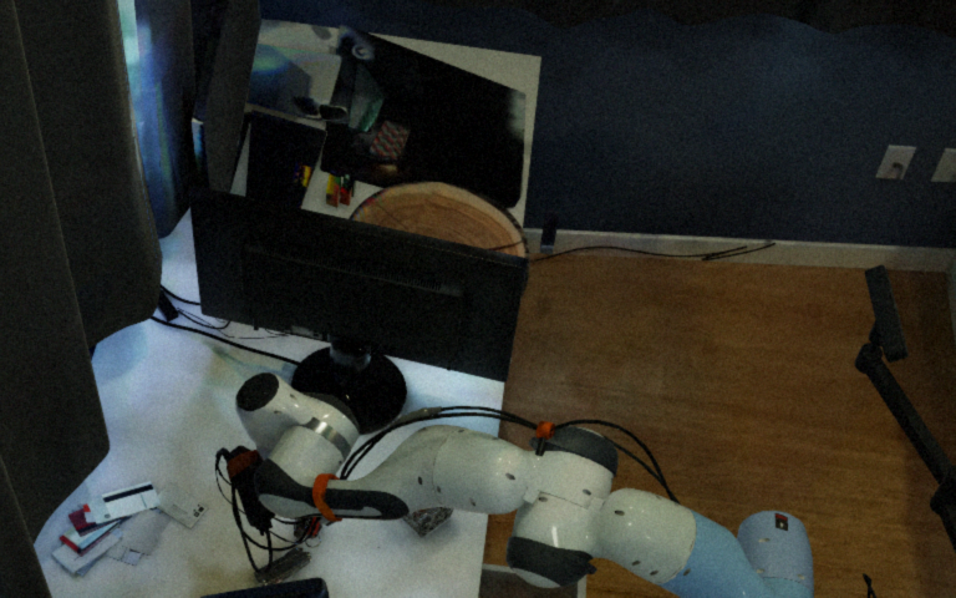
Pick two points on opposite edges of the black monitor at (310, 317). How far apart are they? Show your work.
Physical span ≈ 56.1 cm
Endpoints: (199, 293), (511, 361)
Span in the image = √((511 - 199)² + (361 - 293)²) = 319 px
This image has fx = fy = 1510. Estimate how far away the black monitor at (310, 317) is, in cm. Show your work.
Depth = focal length · physical span / span in the image = 1510 · 56.1 / 319 = 265.6 cm
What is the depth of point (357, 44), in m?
3.343
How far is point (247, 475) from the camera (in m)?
2.311
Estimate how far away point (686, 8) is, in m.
3.236
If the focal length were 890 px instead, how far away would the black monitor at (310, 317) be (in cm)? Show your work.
Depth = focal length · physical span / span in the image = 890 · 56.1 / 319 = 156.5 cm
